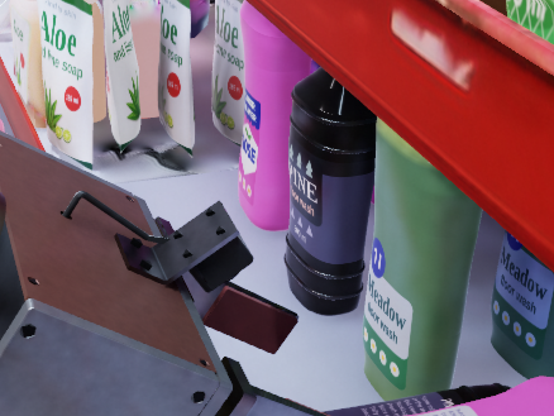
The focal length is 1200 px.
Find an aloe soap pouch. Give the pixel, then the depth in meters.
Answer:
[70, 86], 0.984 meters

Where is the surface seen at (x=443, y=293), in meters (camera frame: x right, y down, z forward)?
(0.093, 0.048, 0.672)

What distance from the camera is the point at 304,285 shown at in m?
0.82

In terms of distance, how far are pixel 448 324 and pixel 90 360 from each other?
328 millimetres

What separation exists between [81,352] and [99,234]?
0.287 feet

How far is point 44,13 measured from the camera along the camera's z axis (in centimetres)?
100.1

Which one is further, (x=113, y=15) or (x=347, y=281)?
(x=113, y=15)

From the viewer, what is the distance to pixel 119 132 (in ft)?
3.38

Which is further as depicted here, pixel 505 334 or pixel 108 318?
pixel 505 334

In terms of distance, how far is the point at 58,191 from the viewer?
490 mm

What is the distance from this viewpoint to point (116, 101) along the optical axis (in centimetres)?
101.9

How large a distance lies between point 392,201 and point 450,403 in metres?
0.12

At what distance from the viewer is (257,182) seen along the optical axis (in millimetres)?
906

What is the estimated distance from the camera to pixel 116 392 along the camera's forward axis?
40.8 centimetres

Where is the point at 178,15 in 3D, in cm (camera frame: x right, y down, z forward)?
(-8.0, -15.8, 98.5)

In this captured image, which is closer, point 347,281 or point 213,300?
point 213,300

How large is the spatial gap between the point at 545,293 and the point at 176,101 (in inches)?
16.21

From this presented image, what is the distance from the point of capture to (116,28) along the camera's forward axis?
1009 mm
